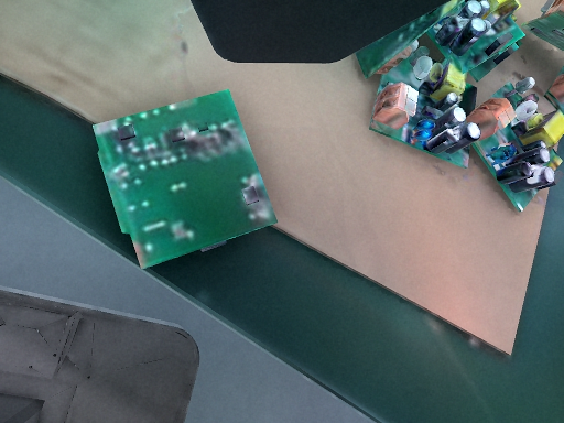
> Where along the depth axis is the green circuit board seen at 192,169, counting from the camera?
11.9 centimeters
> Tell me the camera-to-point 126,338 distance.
55.4 centimeters
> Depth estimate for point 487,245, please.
16.1 centimeters
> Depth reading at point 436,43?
16.3 centimeters
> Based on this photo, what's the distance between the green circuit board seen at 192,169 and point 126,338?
51.8 centimeters
